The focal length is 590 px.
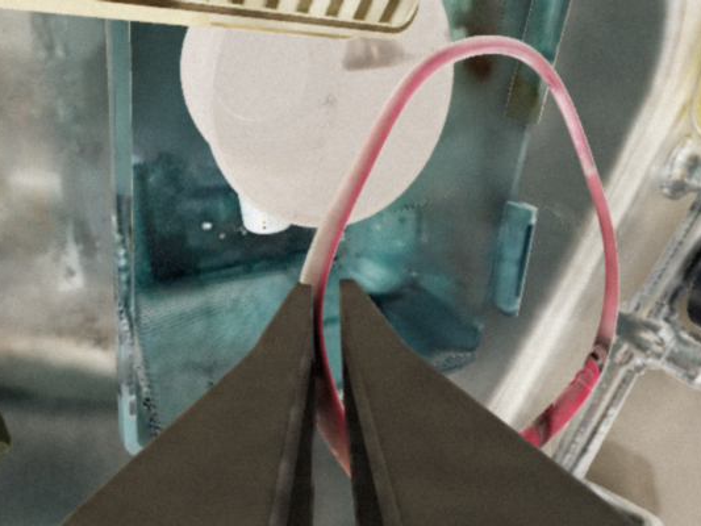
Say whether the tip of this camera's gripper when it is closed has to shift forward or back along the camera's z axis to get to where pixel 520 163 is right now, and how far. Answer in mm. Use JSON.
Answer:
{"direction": "forward", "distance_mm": 197}

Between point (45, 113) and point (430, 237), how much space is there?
0.221 metres

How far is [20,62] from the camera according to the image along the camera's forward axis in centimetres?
27.0

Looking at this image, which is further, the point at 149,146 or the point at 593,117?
the point at 593,117

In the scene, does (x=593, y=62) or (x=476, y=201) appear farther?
(x=593, y=62)

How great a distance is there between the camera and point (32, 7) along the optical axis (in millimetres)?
82

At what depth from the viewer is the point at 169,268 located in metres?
0.350

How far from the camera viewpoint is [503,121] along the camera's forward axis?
0.316 meters

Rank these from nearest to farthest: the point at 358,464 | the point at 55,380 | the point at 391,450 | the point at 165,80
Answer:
the point at 391,450, the point at 358,464, the point at 165,80, the point at 55,380

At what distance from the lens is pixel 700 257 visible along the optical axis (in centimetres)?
34.0

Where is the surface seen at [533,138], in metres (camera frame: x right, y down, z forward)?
(0.116, -0.079, 0.382)

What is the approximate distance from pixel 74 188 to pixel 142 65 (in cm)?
7.3

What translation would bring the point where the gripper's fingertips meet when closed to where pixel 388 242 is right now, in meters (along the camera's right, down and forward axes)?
(0.030, -0.022, 0.271)

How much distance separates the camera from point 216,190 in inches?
13.70

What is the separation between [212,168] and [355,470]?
271 mm

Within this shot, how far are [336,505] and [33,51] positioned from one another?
0.296 meters

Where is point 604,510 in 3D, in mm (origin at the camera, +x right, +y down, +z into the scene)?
(21, 20, 50)

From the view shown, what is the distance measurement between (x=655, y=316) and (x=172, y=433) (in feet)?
1.109

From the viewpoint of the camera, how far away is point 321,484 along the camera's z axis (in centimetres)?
37.3

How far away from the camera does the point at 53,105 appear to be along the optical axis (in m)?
0.285

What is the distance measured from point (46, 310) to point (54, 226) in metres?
0.049

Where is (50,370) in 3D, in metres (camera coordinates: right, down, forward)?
(-0.169, 0.060, 0.329)

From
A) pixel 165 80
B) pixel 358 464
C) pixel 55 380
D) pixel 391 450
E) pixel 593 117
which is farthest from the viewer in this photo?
pixel 593 117

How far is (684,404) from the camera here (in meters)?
0.382

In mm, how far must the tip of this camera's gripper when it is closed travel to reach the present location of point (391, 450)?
62

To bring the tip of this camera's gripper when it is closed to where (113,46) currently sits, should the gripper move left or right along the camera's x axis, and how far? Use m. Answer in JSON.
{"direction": "left", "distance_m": 0.070}

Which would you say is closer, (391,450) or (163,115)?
(391,450)
